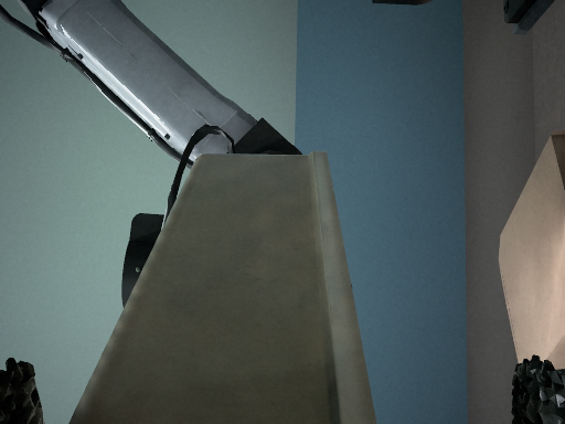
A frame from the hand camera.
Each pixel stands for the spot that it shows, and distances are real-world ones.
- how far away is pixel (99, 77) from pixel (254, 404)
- 0.434 metres.
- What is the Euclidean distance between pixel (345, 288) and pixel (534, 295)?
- 0.995 metres.
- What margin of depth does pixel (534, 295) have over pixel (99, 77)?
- 0.565 metres.
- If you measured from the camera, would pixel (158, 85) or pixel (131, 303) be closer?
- Pixel (131, 303).
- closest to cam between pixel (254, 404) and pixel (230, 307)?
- Pixel (254, 404).
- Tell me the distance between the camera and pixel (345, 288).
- 0.179 metres.
